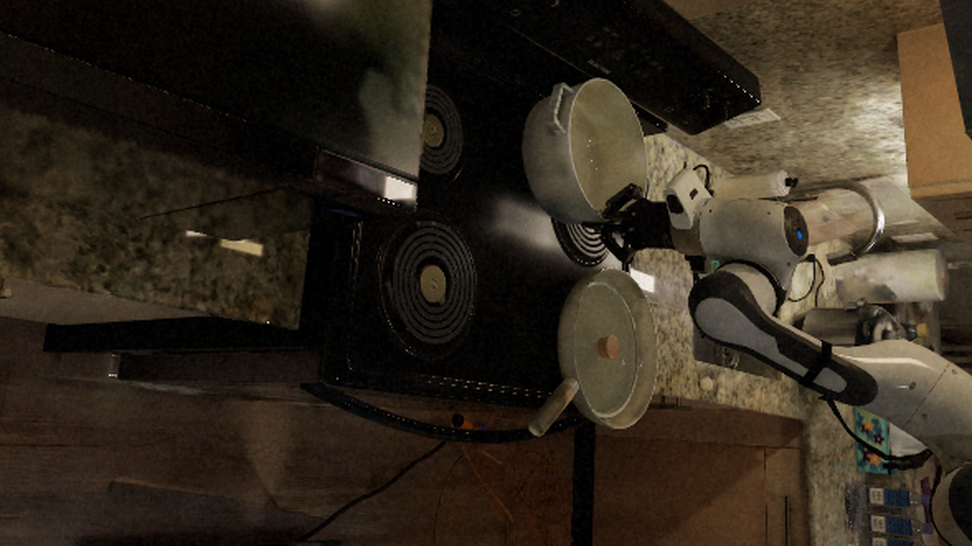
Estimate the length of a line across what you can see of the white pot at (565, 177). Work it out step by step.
Actual size: about 22.4 cm
Edge pixels: (574, 85), (594, 222)
Size in the image = sqrt((594 - 574)^2 + (222 - 85)^2) = 138 px
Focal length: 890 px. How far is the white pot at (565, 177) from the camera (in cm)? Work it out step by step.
Distance = focal length * actual size / size in the image = 890 * 22.4 / 138 = 144.5 cm
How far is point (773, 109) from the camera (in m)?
1.92
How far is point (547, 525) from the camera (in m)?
2.91
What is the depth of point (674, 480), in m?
2.80
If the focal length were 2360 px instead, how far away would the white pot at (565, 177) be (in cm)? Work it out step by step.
Distance = focal length * actual size / size in the image = 2360 * 22.4 / 138 = 383.1 cm
